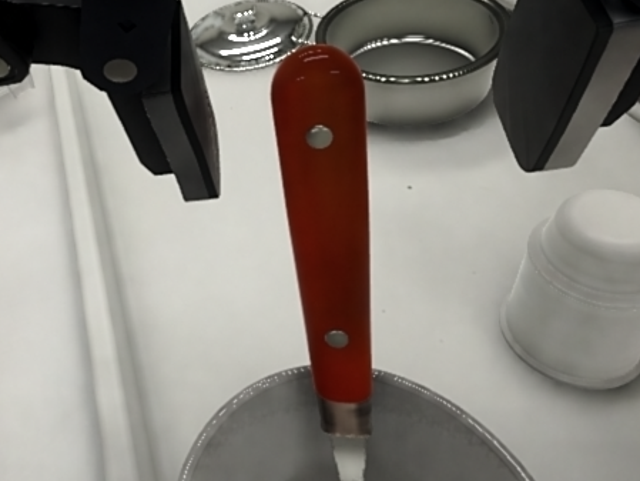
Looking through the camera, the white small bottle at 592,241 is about 23 centimetres away.
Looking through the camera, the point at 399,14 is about 40 centimetres away.
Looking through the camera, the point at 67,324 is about 29 centimetres away.
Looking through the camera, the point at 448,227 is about 32 centimetres away.
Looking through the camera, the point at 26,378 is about 27 centimetres away.
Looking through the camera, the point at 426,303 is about 30 centimetres away.
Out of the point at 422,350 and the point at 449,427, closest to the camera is the point at 449,427.
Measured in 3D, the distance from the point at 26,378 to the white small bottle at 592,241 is 23 centimetres.
